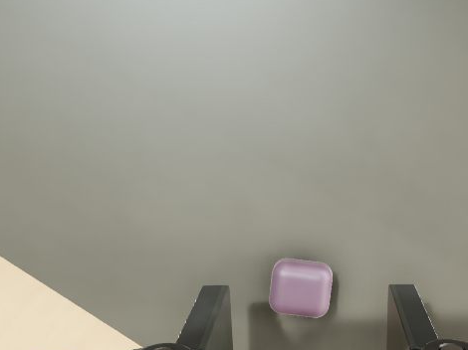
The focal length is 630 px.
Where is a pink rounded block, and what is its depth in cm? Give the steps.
Pixel: (307, 279)
Edges: (270, 284), (330, 291)
Apparent size = √((330 - 270)² + (291 - 284)²) = 60 px
Physical size ≈ 1.8 cm
Distance from the camera = focal length × physical size / apparent size = 630 × 1.8 / 60 = 18.9 cm
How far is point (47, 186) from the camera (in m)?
0.192
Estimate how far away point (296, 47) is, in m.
0.182
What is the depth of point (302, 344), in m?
0.200
